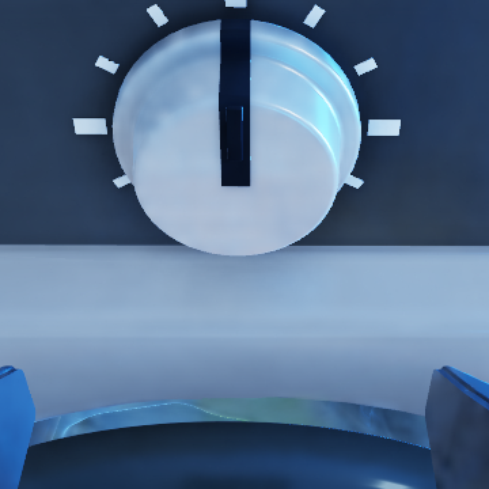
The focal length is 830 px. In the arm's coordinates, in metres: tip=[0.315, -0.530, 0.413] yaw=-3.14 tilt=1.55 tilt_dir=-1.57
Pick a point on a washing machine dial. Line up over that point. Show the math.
Washing machine dial: pixel (197, 125)
Where the gripper would land: below the picture
Gap right in the picture ≈ -0.007 m
Gap up in the picture ≈ 0.045 m
Picture right, in the arm's axes = (cos(yaw), sin(yaw)) = (cos(-3.14), sin(-3.14)) = (-1.000, -0.002)
Picture up, in the arm's axes = (-sin(yaw), cos(yaw)) = (0.002, -1.000)
Move = gap right · picture right + gap up · picture up = -0.007 · (-1.000, -0.002) + 0.045 · (0.002, -1.000) = (0.007, -0.045) m
New position = tip + move = (0.315, -0.530) + (0.007, -0.045) = (0.322, -0.575) m
Distance to move = √(0.007² + (-0.045)²) = 0.046 m
Lined up before moving (within 0.02 m)? 0.046 ≥ 0.02, so no
